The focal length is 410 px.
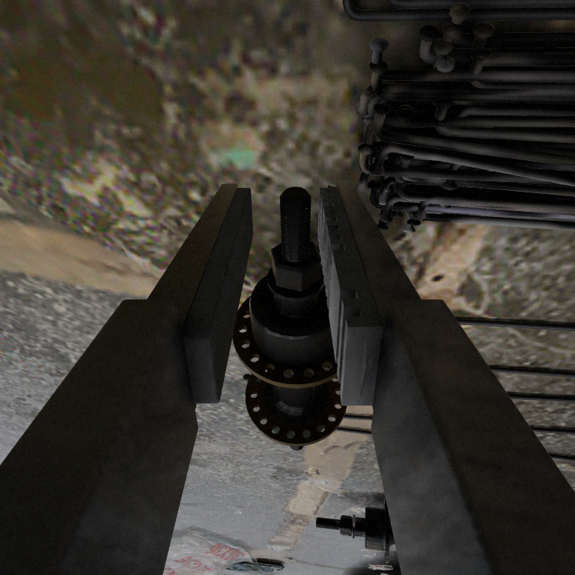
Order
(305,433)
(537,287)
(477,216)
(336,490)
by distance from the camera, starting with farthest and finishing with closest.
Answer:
(336,490)
(305,433)
(537,287)
(477,216)

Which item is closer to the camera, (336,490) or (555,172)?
(555,172)

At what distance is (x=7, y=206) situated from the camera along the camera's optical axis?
0.470 ft

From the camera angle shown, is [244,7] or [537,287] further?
[537,287]

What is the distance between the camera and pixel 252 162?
118 millimetres

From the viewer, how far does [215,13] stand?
0.091 m

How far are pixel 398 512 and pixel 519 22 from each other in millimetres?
97

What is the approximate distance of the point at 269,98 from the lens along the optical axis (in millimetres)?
104

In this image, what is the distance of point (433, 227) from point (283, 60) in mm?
65

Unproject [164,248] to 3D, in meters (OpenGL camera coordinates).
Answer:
(-0.045, 0.014, -0.149)

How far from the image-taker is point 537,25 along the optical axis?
0.085 metres

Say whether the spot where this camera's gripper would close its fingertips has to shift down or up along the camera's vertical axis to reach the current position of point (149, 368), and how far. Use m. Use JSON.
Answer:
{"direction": "down", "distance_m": 0.024}

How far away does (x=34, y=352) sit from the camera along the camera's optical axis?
221 mm

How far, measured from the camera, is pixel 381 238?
65 mm

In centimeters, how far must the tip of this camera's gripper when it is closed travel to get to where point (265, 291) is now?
4.0

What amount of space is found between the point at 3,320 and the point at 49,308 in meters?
0.034

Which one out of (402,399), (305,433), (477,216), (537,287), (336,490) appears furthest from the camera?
(336,490)

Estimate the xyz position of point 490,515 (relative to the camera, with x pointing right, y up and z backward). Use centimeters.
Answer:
(1.1, -1.3, -2.3)

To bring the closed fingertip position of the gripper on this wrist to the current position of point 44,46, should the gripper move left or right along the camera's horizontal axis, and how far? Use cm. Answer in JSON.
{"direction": "left", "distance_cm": 6.0}

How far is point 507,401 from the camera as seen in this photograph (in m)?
0.030

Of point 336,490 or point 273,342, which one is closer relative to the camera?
point 273,342

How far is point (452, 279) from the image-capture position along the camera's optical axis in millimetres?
142

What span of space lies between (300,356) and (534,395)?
12.9 cm

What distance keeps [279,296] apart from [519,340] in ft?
0.346

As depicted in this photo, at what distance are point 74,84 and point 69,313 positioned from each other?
0.371ft

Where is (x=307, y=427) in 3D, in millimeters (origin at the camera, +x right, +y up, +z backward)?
(8, -55, -161)

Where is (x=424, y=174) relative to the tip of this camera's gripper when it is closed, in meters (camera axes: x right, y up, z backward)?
(0.034, 0.010, -0.006)
